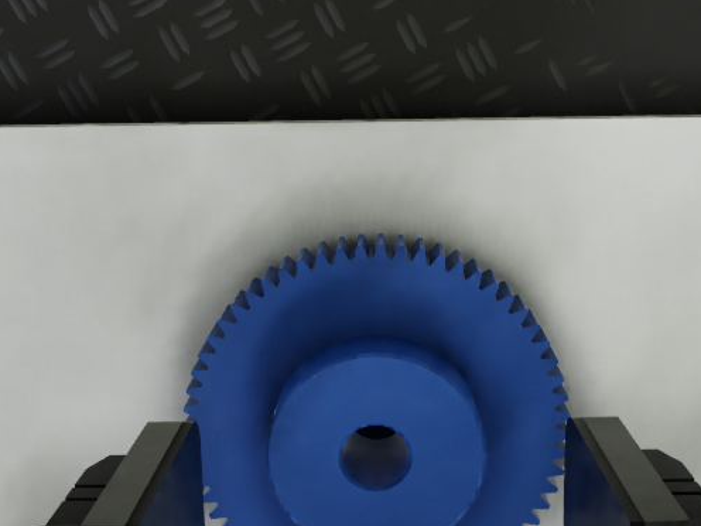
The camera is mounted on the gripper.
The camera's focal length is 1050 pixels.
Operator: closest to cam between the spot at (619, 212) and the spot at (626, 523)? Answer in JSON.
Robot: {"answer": "spot at (626, 523)"}
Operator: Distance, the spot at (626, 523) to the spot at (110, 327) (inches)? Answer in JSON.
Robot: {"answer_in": 3.8}
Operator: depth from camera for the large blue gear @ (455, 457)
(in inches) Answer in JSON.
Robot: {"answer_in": 6.3}
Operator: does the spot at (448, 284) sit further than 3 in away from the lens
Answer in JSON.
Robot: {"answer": true}
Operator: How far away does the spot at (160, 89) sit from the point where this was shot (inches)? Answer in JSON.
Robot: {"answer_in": 6.9}
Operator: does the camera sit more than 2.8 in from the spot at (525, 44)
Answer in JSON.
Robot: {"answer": true}
